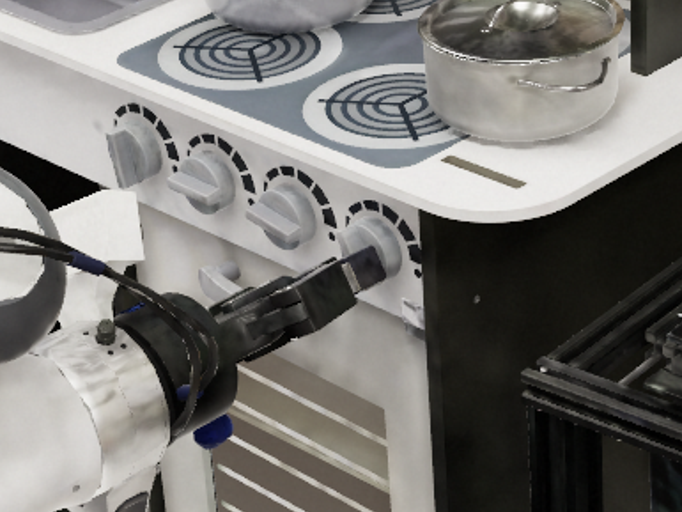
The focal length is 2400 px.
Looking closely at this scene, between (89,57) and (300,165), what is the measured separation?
18.6cm

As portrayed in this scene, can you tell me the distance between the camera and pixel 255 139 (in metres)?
1.429

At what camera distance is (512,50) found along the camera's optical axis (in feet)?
4.496

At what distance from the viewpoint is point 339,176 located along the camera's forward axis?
1386mm

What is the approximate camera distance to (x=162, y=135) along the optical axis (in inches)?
60.07

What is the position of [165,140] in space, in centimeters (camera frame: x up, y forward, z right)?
(7.3, 152.6, -11.2)

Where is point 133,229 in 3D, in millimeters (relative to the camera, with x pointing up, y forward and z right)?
(14, 1246, -108)

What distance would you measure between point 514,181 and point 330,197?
0.127m

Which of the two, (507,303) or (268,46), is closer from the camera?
(507,303)

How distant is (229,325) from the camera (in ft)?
4.249

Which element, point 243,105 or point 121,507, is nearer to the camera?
point 121,507

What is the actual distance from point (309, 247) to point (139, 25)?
21.9cm

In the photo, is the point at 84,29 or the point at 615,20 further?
the point at 84,29

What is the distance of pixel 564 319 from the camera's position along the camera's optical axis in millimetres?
1475

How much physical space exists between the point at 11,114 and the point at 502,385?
0.417 metres

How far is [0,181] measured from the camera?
1149 mm

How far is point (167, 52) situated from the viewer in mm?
1536
